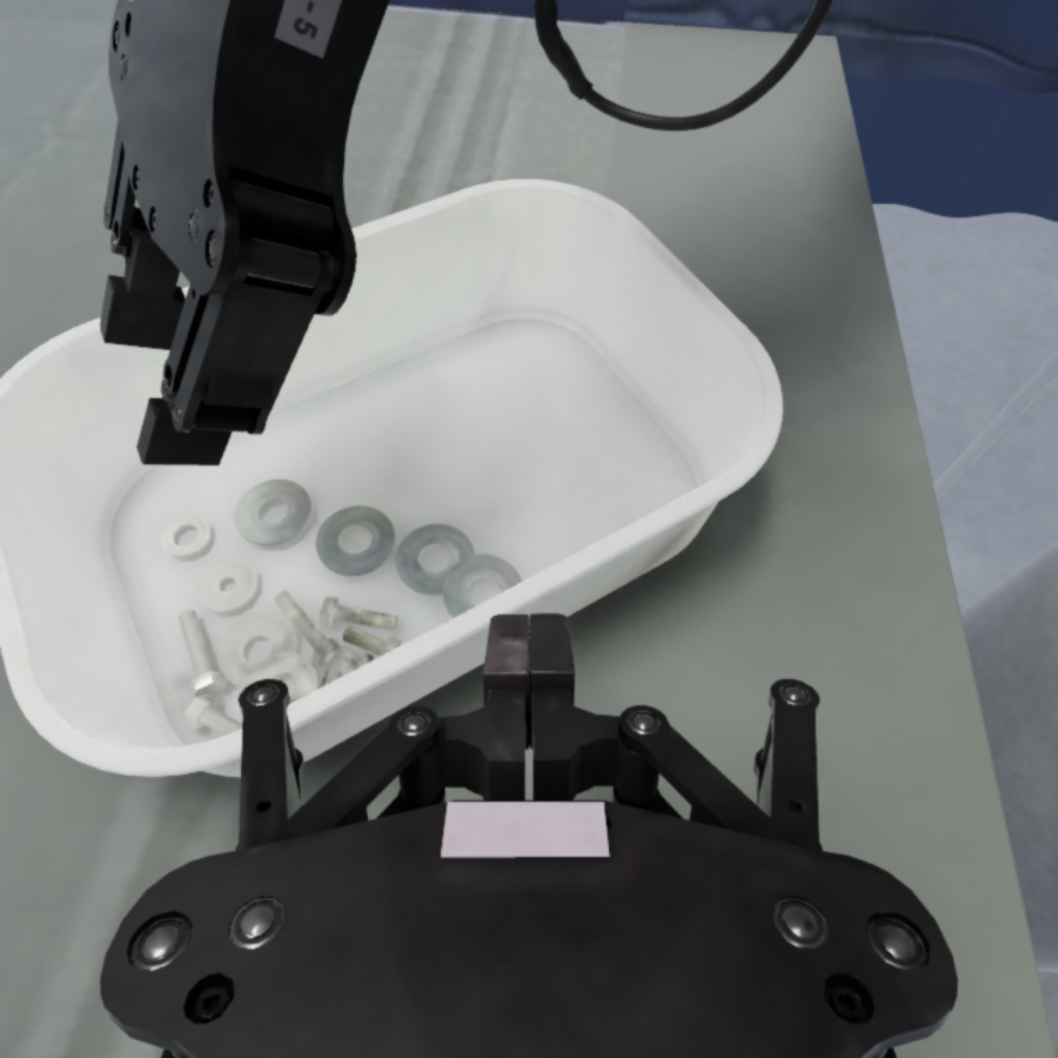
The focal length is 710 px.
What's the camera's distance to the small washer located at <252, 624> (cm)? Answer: It's roughly 24.6 centimeters from the lens.
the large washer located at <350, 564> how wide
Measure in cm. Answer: 2.9 centimeters or so.
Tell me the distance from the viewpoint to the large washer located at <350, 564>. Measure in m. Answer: That's 0.258 meters.
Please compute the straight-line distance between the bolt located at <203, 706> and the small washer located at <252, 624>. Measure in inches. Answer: I get 1.3 inches.
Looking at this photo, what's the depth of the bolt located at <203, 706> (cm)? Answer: Depth: 22.4 centimeters.
